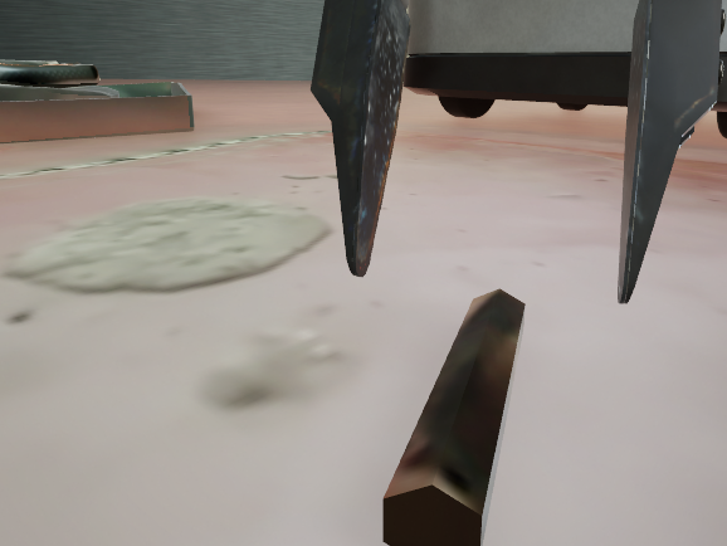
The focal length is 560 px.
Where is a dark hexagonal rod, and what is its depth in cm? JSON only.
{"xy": [459, 478], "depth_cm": 7.6}
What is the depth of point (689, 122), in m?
0.092
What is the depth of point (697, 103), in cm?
9.2
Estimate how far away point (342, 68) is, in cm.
10.7
